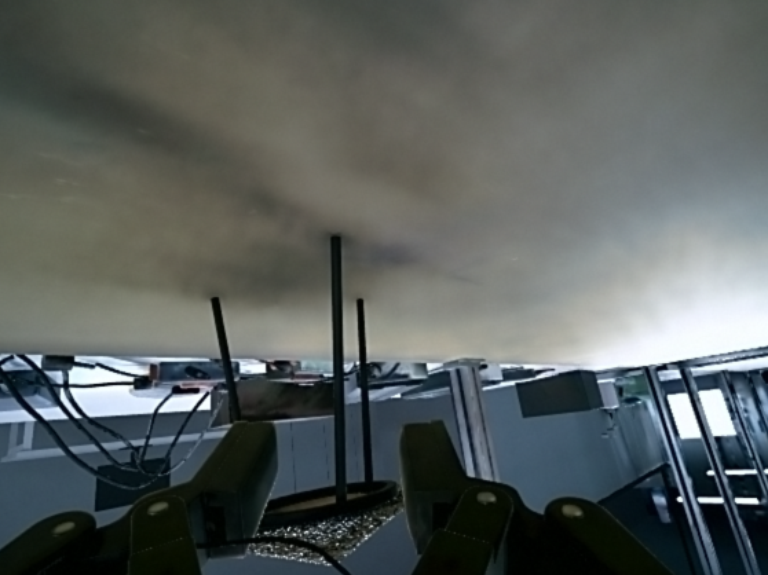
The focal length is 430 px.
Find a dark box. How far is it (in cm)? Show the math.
Pixel: (585, 396)
Endpoints: (519, 402), (598, 387)
Apparent size = sqrt((598 - 519)^2 + (402 - 387)^2) = 80 px
Real size: about 29.7 cm
Distance from the camera = focal length * real size / apparent size = 430 * 29.7 / 80 = 159.6 cm
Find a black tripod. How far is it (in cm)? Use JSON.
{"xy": [284, 517], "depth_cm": 19.6}
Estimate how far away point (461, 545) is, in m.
0.083
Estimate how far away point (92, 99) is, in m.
0.117
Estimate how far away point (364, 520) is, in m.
0.192
